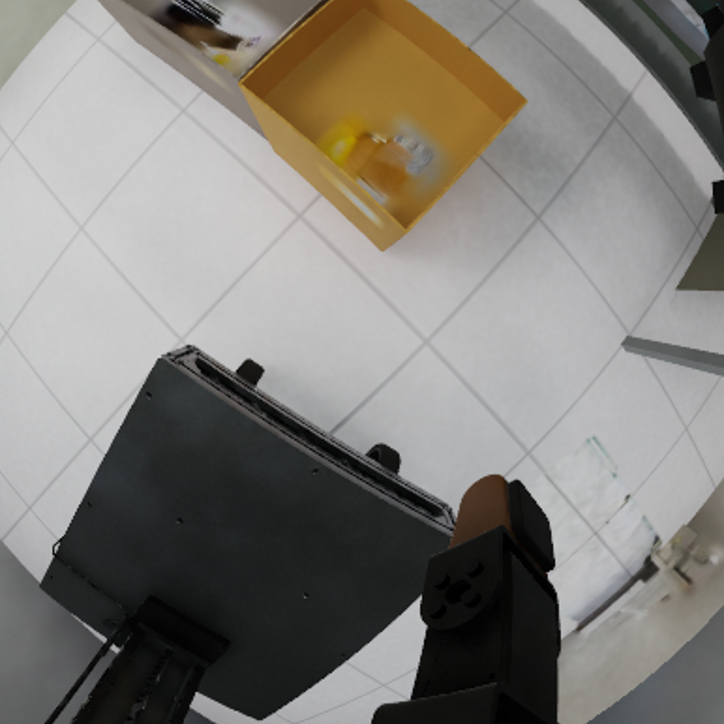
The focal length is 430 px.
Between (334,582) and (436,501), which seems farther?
(436,501)

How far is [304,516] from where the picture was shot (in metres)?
0.60

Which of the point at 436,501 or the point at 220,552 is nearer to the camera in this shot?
the point at 220,552

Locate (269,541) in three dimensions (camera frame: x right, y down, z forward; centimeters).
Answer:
(-12.6, 27.0, 60.3)

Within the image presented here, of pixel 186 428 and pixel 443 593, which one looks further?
pixel 186 428

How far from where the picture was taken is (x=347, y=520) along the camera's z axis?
601mm

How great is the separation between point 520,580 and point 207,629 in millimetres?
750

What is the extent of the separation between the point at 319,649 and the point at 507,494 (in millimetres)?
719

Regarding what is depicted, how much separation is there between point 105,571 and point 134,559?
0.249 ft

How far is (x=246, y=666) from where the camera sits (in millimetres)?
655

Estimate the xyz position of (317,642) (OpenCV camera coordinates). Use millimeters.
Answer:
(-49, 486, 645)

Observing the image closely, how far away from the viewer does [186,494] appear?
585mm

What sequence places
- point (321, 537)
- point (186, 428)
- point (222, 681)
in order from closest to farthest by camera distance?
1. point (186, 428)
2. point (321, 537)
3. point (222, 681)

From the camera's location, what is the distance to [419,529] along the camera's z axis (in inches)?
23.98

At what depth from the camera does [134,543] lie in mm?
599

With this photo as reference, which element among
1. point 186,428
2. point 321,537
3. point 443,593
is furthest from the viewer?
point 321,537

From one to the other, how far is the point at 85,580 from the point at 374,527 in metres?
0.52

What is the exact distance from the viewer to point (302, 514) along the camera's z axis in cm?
59.6

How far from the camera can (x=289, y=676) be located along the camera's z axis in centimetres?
66.2

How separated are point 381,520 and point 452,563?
1.775ft

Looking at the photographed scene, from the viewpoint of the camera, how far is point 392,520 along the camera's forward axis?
60.4 cm

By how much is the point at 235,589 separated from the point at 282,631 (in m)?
0.12

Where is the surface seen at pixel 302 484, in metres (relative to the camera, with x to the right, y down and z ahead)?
(-0.077, 0.172, 0.587)
